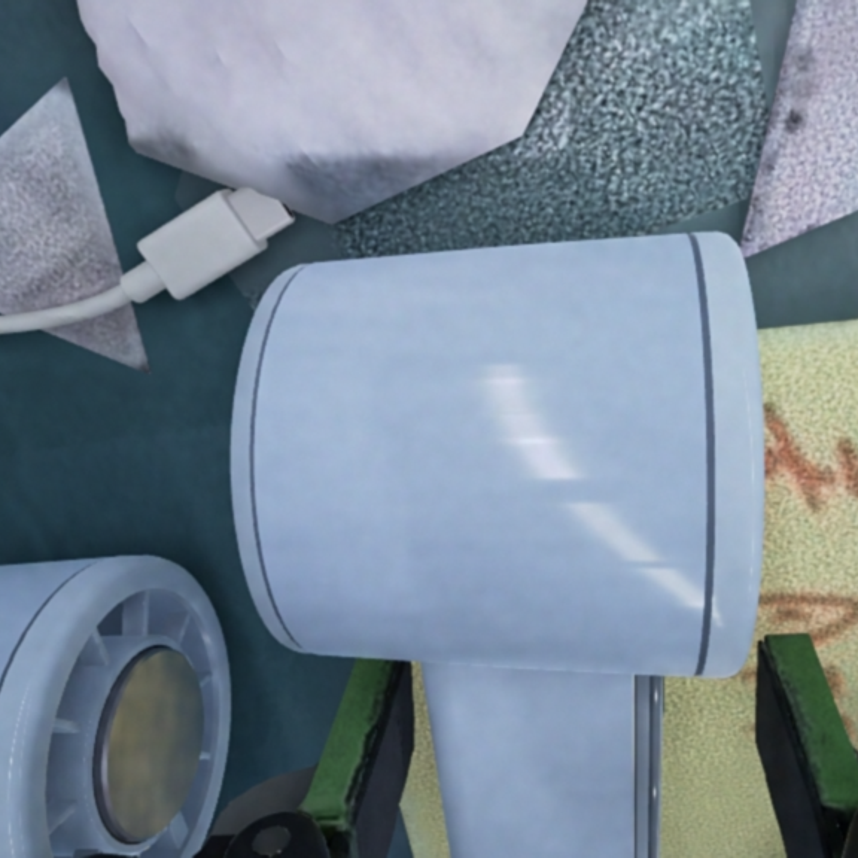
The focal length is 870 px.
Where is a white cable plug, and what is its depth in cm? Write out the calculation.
Location: (228, 234)
Opposite edges: (125, 293), (274, 199)
Size in the image = √((274 - 125)² + (293 - 199)²) = 176 px
True size ≈ 2.9 cm
Distance = focal length · true size / size in the image = 870 · 2.9 / 176 = 14.3 cm
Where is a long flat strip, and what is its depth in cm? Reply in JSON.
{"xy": [817, 82], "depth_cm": 12.8}
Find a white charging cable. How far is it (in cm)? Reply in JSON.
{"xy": [2, 323], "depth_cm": 14.3}
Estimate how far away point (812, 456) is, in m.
0.15
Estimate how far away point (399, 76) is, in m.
0.12
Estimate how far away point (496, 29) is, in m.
0.12
